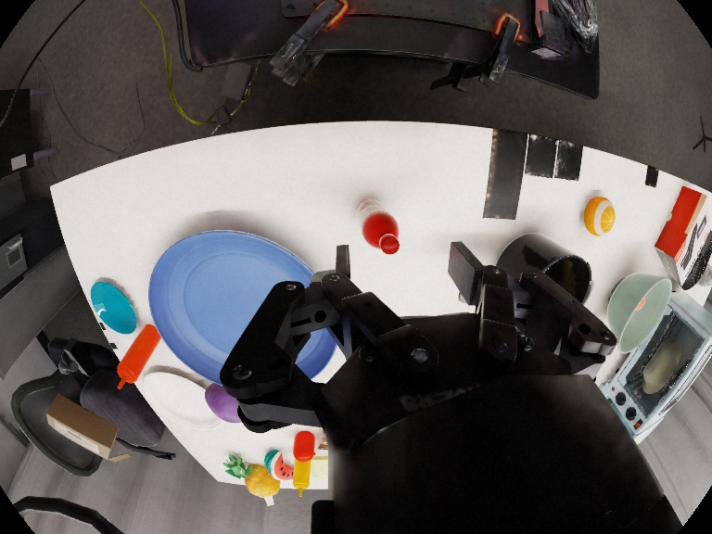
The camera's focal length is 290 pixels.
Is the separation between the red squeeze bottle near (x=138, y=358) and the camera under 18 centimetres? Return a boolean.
false

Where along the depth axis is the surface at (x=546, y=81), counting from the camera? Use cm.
27.1 centimetres

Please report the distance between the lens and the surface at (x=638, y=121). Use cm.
89.7 centimetres

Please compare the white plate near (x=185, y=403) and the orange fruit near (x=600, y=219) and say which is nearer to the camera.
the orange fruit

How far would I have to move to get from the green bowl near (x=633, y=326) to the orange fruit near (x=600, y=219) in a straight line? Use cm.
31.6 centimetres

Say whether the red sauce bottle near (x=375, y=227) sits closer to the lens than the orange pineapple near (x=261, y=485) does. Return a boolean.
true

